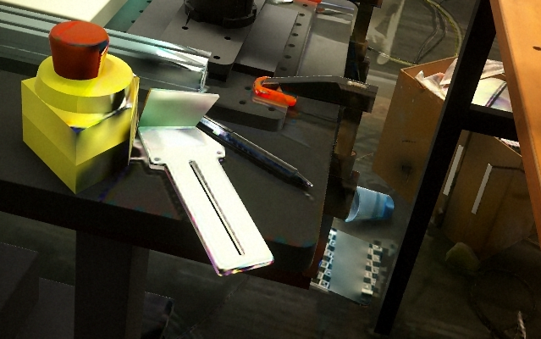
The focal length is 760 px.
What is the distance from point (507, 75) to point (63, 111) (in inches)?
14.87

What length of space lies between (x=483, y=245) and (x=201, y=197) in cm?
133.9

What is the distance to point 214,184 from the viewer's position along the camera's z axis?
0.563 m

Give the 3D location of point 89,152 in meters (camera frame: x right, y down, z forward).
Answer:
(-0.125, -0.012, 0.525)

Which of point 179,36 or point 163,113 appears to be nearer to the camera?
point 163,113

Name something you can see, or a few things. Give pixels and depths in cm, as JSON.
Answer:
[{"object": "pen", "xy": [225, 131], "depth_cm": 61.1}, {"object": "emergency stop button", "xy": [96, 120], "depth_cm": 52.0}, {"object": "white bracket", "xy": [172, 119], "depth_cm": 61.1}]

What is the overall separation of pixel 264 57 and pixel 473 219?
3.920ft

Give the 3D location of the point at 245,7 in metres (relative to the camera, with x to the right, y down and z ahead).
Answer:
(-0.024, -0.150, 0.707)

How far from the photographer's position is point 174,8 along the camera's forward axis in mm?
747

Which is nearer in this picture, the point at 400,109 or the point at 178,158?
the point at 178,158

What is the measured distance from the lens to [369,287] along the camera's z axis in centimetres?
165.4

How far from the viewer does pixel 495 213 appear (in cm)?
171.1

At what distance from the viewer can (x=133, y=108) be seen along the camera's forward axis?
55.4cm

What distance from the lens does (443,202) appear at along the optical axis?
1.841m

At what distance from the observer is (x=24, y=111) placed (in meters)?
0.557

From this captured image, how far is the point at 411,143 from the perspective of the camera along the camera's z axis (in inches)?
74.19

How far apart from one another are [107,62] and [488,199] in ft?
4.345
